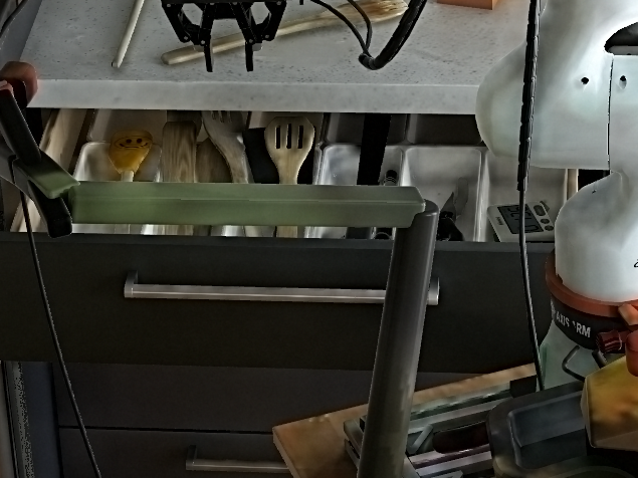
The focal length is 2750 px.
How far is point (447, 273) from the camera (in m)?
2.898
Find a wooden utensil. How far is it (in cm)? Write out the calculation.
Location: (289, 169)
Opposite edges: (267, 150), (310, 150)
Size in the image = 310 - 267 = 43 px
Actual size: about 5.0 cm
Depth = focal length * actual size / size in the image = 2750 * 5.0 / 43 = 319.8 cm
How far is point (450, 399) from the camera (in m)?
2.793
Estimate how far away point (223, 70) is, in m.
3.136
